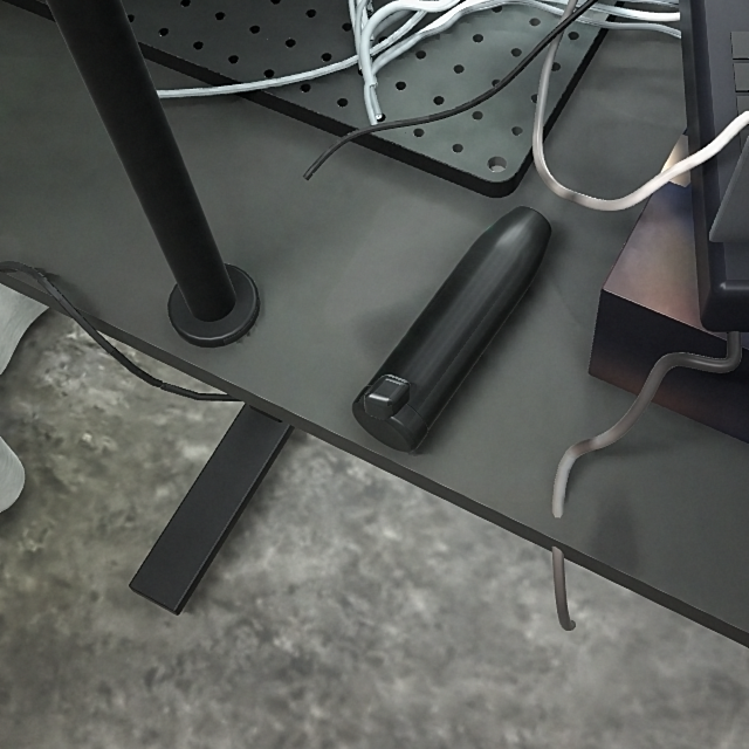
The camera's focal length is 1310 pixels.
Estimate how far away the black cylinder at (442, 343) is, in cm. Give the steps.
True span ≈ 15.2 cm
Endpoints: (375, 438), (537, 211)
Span in pixels = sqrt((537 - 375)^2 + (438 - 211)^2) = 279 px
Distance from the camera = focal length * true span / span in pixels = 1310 * 15.2 / 279 = 71.4 cm
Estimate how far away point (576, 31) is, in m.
0.78
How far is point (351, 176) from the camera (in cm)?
76.4
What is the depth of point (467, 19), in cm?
78.8
